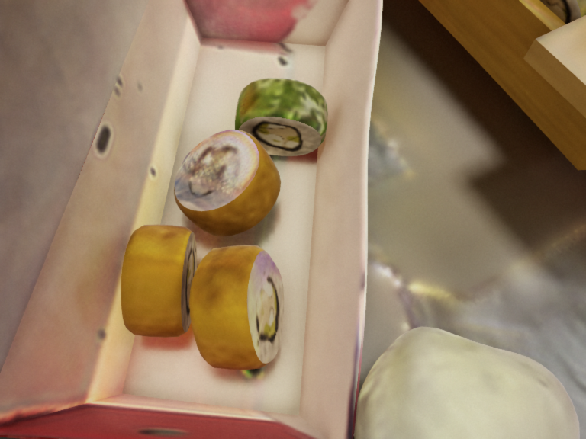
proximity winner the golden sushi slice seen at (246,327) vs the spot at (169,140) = the golden sushi slice seen at (246,327)
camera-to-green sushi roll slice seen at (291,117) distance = 0.220 m
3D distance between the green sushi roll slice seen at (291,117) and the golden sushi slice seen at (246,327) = 0.098 m
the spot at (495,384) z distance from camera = 0.152 m
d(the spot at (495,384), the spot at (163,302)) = 0.112 m
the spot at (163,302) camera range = 0.176 m
